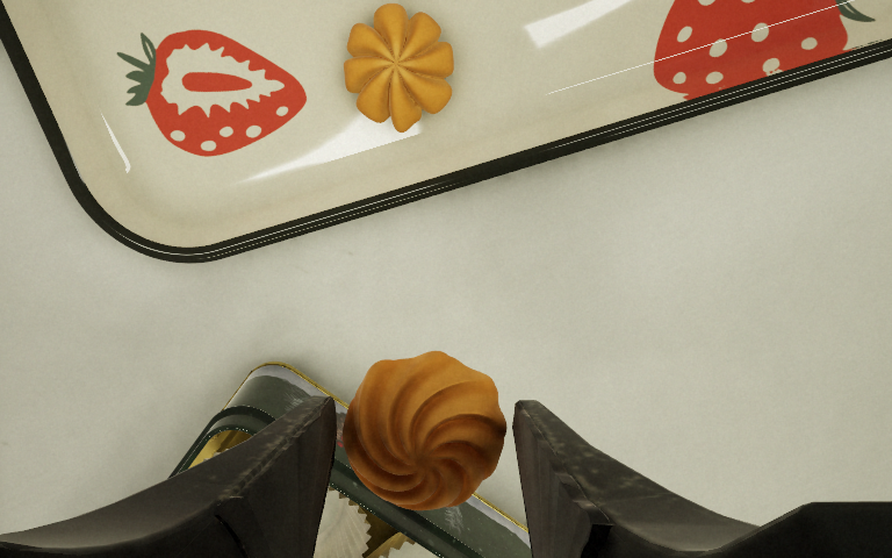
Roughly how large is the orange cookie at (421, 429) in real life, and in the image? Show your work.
True size: about 4.0 cm
Endpoints: (354, 396), (496, 467)
Apparent size = sqrt((496 - 354)^2 + (467 - 396)^2) = 159 px
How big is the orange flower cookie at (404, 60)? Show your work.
True size: about 3.8 cm
Endpoints: (352, 92), (438, 41)
Apparent size = sqrt((438 - 352)^2 + (92 - 41)^2) = 100 px
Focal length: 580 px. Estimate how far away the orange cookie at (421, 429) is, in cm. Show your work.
Distance from the camera = focal length * true size / apparent size = 580 * 4.0 / 159 = 14.6 cm
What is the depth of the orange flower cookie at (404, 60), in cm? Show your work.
Distance from the camera = focal length * true size / apparent size = 580 * 3.8 / 100 = 22.0 cm
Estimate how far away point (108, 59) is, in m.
0.223
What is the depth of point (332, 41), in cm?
22.2
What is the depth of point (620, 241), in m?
0.248
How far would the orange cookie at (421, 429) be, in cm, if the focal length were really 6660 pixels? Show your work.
Distance from the camera = focal length * true size / apparent size = 6660 * 4.0 / 159 = 167.5 cm
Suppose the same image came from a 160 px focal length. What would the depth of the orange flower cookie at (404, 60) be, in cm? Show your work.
Distance from the camera = focal length * true size / apparent size = 160 * 3.8 / 100 = 6.1 cm
